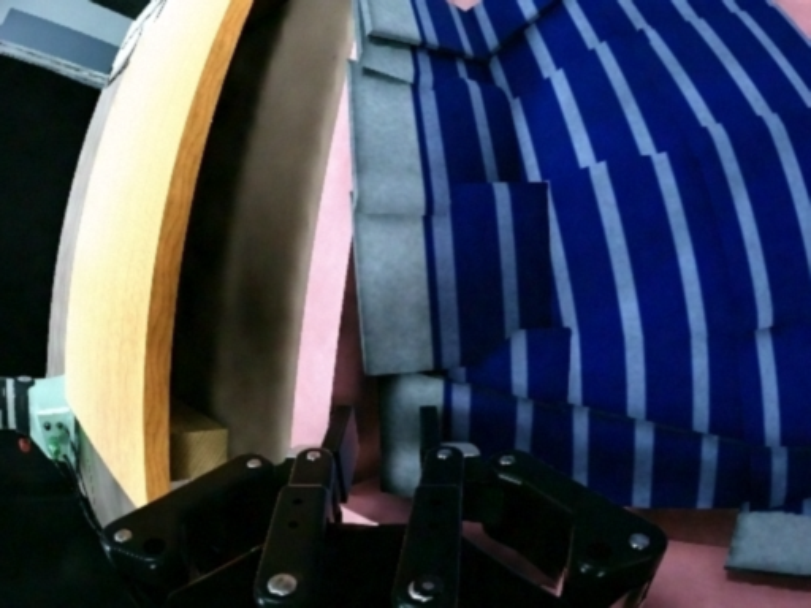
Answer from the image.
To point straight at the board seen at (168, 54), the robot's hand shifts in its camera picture up.
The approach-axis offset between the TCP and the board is 0.182 metres.
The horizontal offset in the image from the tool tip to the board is 0.230 metres left.
